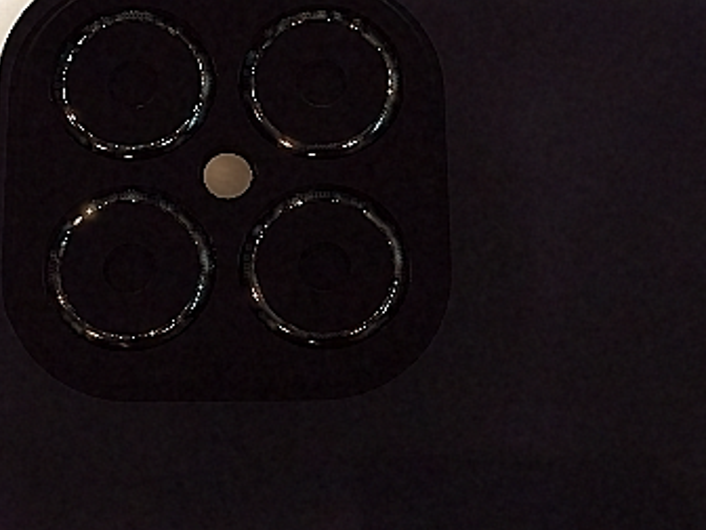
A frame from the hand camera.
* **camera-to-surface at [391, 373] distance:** 0.173 m.
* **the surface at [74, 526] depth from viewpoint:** 0.168 m.
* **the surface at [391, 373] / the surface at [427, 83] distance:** 0.030 m.
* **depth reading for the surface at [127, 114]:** 0.179 m.
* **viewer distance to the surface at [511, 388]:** 0.174 m.
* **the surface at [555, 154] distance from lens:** 0.181 m.
